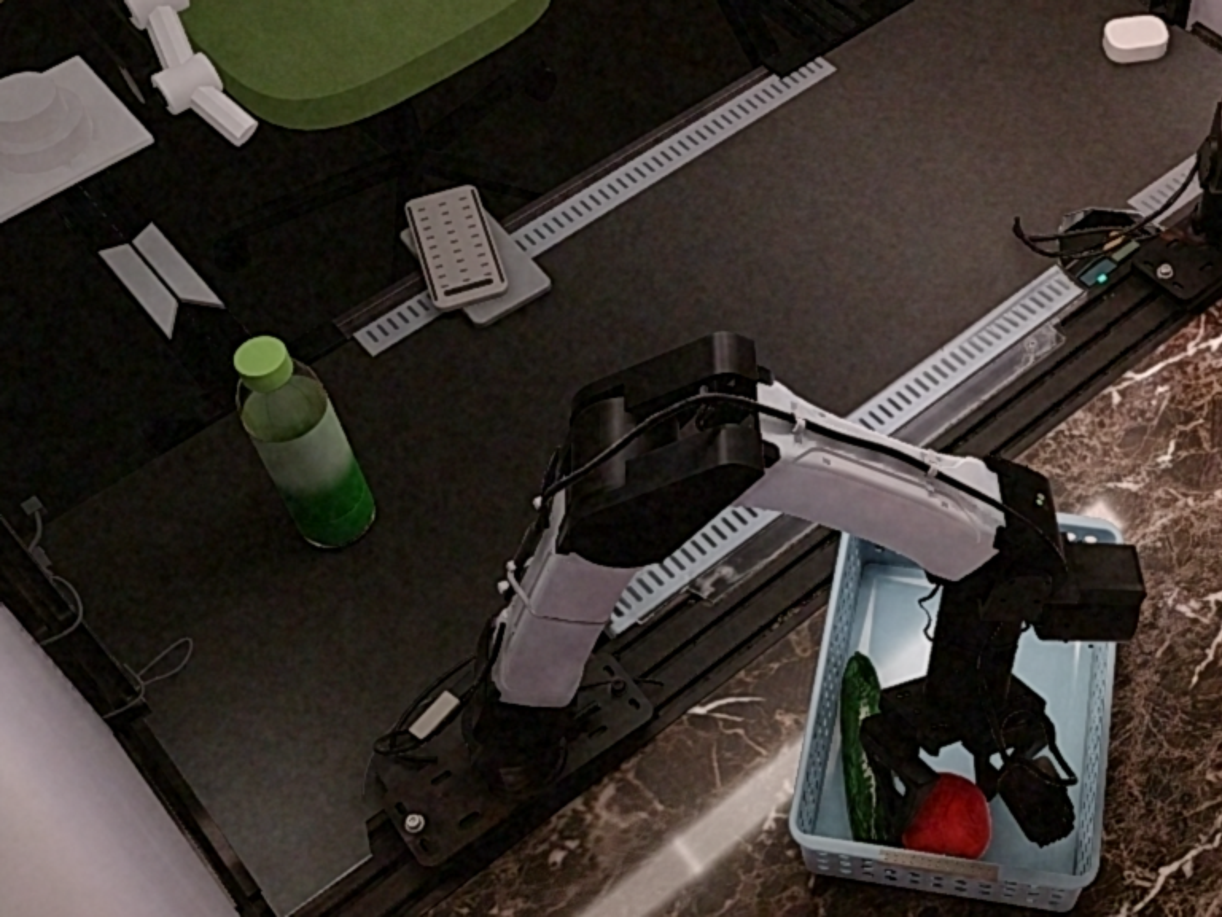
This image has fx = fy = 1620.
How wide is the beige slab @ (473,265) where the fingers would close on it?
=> 0.2 ft
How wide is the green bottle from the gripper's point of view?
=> 0.2 ft
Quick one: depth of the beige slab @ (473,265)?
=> 4.9 ft
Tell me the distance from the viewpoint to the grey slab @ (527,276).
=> 4.9 ft
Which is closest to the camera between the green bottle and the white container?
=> The green bottle
